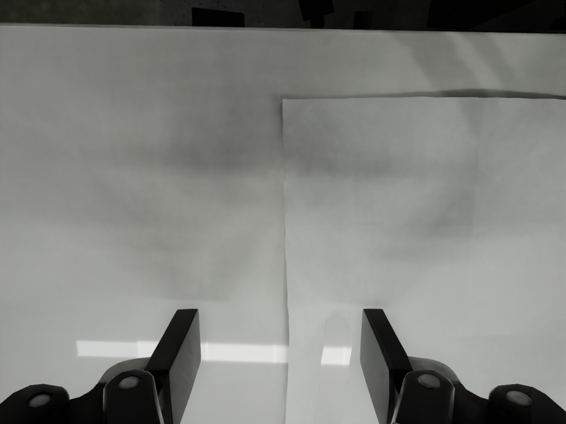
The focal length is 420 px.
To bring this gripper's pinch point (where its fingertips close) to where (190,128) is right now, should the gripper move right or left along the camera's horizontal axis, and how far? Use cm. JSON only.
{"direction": "left", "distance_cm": 3.2}

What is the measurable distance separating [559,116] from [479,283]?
2.55 inches

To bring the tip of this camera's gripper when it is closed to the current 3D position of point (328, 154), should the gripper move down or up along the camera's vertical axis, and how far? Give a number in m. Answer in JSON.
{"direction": "up", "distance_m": 0.063}

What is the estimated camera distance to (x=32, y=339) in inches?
6.68

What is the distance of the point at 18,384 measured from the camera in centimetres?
17.5

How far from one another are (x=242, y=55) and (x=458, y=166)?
84 mm

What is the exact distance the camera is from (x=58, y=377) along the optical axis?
17.4 centimetres

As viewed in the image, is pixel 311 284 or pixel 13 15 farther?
pixel 13 15

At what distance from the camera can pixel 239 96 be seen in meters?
0.15

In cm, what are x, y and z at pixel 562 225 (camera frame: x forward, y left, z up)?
(15.4, -10.3, -0.5)

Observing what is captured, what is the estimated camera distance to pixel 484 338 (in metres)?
0.17

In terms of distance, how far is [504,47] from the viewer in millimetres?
140

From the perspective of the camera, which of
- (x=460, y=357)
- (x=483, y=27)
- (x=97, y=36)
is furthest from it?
(x=483, y=27)

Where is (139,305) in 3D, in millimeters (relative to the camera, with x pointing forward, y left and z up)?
(165, 57, -37)

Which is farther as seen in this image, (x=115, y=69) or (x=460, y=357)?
(x=460, y=357)

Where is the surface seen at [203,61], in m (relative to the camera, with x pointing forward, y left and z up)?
(0.143, 0.027, 0.052)

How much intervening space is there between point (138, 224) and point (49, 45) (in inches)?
2.70

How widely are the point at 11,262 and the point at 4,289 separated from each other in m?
0.01

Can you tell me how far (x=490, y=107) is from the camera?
141mm

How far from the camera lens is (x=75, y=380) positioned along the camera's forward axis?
0.571 ft

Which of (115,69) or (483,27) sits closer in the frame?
(115,69)

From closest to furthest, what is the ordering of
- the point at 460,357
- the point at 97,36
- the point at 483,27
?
1. the point at 97,36
2. the point at 460,357
3. the point at 483,27

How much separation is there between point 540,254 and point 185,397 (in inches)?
5.33

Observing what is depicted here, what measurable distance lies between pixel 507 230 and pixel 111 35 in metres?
0.16

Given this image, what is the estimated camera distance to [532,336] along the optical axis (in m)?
0.16

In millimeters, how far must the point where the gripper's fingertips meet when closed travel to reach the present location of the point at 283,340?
20

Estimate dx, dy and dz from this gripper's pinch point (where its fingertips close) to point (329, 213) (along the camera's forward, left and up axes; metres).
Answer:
(0.004, -0.018, 0.042)
